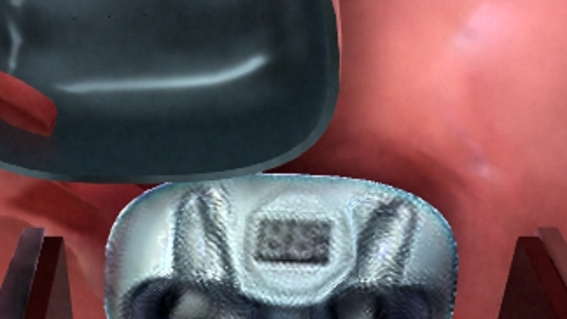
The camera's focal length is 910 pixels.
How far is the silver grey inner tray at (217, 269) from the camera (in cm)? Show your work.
Physical span ~ 6.0 cm
Edge pixels: (103, 279), (456, 279)
Apparent span = 456 - 103 = 353 px
Depth = focal length * physical span / apparent span = 910 * 6.0 / 353 = 15.5 cm
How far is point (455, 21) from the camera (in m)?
0.14
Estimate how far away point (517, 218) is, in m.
0.16
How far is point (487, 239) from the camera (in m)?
0.16
